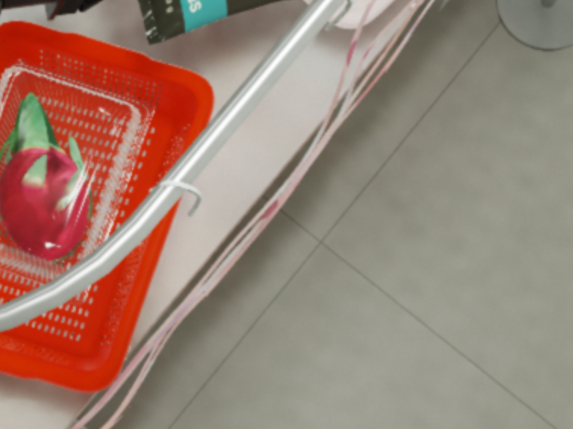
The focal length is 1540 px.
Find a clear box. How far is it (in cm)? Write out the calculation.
Position in the image: (61, 170)
Endpoints: (7, 281), (82, 77)
Size in the image = √((82 − 7)² + (281 − 77)²) = 217 px
Physical size ≈ 23.6 cm
Depth = focal length × physical size ÷ size in the image = 1540 × 23.6 ÷ 217 = 167.5 cm
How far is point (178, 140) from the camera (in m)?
1.669
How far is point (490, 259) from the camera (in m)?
2.394
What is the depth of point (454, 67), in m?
2.483
